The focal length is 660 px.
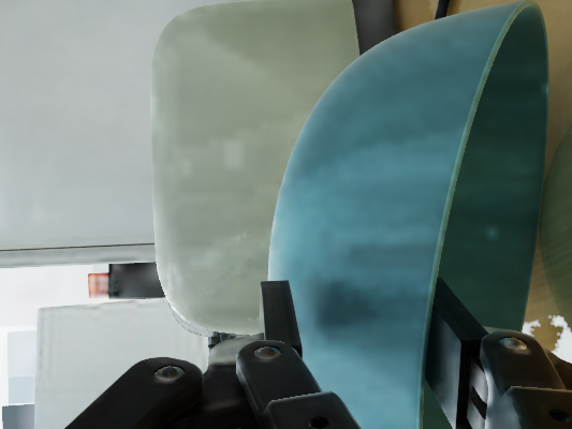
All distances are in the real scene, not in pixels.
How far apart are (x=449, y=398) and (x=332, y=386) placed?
0.040m

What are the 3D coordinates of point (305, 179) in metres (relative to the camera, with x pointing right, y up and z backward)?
(0.005, 0.010, -0.182)

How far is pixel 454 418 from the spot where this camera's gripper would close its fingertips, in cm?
4.2

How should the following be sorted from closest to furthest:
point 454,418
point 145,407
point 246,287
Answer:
point 145,407 < point 454,418 < point 246,287

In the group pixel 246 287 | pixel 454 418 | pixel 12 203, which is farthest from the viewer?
pixel 12 203

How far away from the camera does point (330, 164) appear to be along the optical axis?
0.578 feet

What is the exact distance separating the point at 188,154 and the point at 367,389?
0.991 feet

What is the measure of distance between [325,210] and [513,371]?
6.9cm

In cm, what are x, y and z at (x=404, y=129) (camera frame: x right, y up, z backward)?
(2.9, 2.1, -16.5)

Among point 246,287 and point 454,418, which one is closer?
point 454,418

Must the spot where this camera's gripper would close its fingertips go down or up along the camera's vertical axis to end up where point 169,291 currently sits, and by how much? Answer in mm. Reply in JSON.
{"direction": "down", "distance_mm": 25}

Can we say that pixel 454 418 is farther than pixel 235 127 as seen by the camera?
No

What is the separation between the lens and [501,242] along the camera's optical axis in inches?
11.92

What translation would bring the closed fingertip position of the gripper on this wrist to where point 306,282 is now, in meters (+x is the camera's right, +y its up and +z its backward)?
(-0.011, 0.008, -0.002)

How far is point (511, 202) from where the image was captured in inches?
11.77

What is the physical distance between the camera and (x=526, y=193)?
0.971ft

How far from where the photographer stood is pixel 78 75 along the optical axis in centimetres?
66.7

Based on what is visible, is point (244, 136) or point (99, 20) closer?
point (244, 136)

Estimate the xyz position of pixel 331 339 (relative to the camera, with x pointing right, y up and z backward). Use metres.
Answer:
(0.012, -0.033, -0.171)

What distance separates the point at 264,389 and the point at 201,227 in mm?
328

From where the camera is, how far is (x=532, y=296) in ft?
1.006

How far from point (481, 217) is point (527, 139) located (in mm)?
41

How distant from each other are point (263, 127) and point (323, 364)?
0.291m

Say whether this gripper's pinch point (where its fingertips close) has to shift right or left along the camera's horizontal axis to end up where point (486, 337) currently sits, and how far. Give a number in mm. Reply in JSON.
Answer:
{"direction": "right", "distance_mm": 23}

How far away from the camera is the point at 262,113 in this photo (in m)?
0.450

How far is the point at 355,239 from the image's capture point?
0.164m

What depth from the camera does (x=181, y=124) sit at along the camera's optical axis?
0.447m
